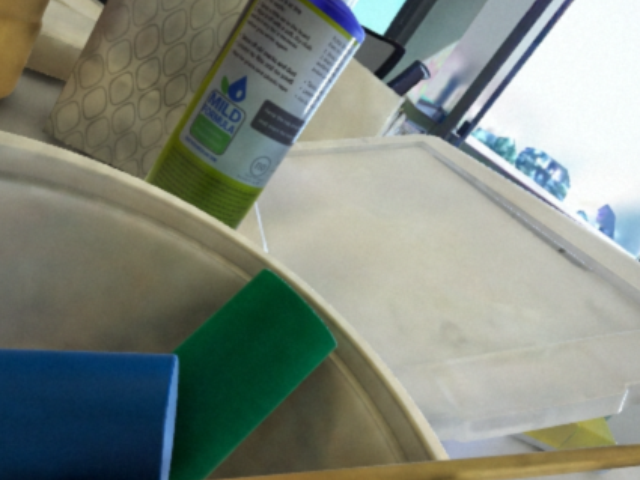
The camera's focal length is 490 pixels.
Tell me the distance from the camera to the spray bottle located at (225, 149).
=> About 21.2 centimeters.
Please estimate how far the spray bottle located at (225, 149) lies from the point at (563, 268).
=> About 17.8 centimeters.
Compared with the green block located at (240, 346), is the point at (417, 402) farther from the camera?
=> Yes.
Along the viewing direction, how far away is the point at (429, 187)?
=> About 35.8 centimeters.
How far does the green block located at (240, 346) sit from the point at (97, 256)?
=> About 5.2 centimeters.
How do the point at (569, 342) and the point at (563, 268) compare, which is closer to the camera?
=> The point at (569, 342).
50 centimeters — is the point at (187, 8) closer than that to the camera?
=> Yes.
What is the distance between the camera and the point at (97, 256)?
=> About 13.8 centimeters.
